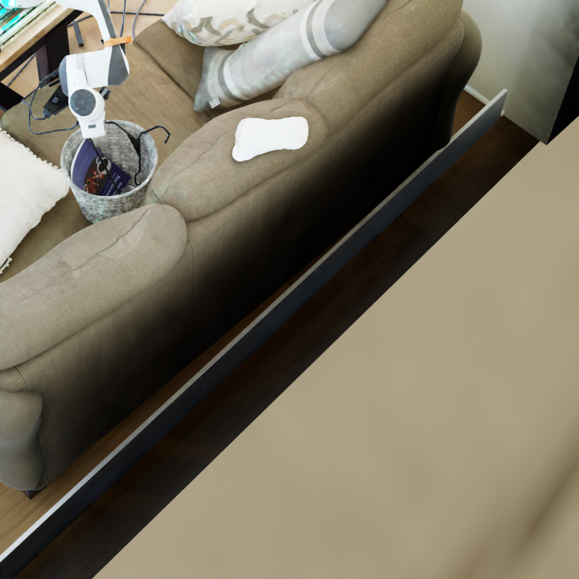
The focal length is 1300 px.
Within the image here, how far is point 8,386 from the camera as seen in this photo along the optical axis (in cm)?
336.9

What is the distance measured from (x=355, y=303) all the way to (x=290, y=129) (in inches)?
36.95

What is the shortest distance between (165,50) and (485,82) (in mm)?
1265

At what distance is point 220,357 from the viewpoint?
13.428ft

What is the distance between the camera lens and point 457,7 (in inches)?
158.52

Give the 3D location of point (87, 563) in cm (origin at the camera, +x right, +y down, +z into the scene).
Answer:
(-60.6, 82.1, 389.2)

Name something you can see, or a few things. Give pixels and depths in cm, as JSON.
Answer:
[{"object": "black hanger", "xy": [137, 140], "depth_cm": 387.1}, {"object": "striped pillow", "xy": [336, 22], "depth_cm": 384.1}, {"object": "sofa cushion", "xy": [73, 278], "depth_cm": 340.3}, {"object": "white folded cloth", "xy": [256, 140], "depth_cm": 365.3}]

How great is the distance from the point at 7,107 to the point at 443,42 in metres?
1.621

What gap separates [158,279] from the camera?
11.651 ft

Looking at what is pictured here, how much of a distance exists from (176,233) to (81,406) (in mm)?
614

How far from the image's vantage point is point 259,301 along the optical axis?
14.079ft

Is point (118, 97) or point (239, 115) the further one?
point (118, 97)

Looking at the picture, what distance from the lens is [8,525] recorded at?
3940 millimetres

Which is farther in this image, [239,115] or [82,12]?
[82,12]

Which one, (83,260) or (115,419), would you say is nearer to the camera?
(83,260)

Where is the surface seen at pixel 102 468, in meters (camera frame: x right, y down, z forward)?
(-0.558, 0.534, 3.874)

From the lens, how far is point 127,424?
414.7cm

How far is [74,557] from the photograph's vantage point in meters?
3.900
